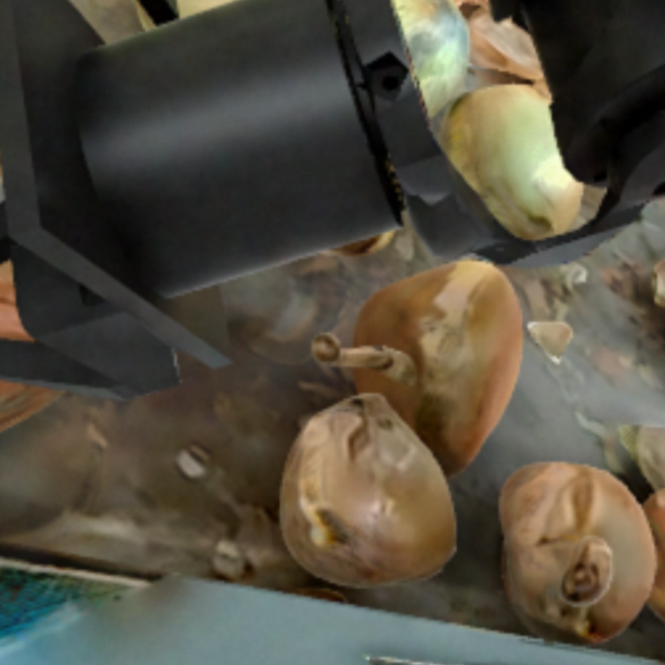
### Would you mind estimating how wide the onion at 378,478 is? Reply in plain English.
Around 2.7 in across.

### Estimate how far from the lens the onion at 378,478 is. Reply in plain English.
Depth: 15.6 in.

